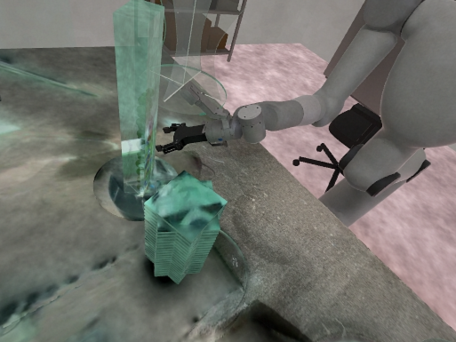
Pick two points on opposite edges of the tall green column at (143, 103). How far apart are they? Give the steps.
Actual span ~ 41.3 cm
Edge pixels: (130, 220), (155, 4)
Span in the image = sqrt((155 - 130)**2 + (220 - 4)**2) = 217 px
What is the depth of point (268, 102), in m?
0.691
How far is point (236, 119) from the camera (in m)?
0.633
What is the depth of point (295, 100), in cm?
71.9
